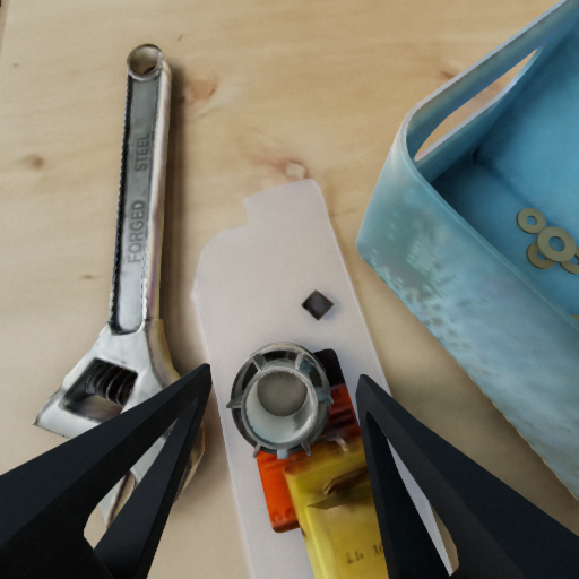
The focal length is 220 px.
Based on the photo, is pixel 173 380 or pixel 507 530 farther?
pixel 173 380

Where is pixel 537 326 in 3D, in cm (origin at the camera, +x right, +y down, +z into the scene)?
(7.0, 1.0, 6.2)

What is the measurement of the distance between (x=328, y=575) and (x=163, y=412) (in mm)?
110

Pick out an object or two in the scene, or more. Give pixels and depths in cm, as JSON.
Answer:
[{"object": "small flat washer", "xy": [529, 256], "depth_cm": 13.4}, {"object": "silver adjustable wrench", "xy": [127, 352], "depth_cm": 11.3}, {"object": "grey finned cylinder", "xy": [270, 392], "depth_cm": 11.8}]

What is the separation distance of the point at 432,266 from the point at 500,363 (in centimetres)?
5.2

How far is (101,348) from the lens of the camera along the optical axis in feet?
0.37

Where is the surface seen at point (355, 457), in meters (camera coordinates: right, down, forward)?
(0.032, 0.082, 0.107)

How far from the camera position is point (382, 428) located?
0.08m

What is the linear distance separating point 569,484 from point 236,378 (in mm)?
170

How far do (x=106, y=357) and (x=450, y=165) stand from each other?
23.0cm

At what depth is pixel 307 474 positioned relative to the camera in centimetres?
10.6

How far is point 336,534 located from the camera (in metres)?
0.10

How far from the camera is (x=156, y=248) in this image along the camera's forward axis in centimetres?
13.2

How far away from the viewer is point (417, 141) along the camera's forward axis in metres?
0.08

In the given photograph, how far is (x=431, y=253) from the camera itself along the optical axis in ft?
0.25

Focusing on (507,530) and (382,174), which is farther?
(382,174)

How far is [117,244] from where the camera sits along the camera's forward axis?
12.7 centimetres

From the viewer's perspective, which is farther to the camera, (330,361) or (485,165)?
(485,165)
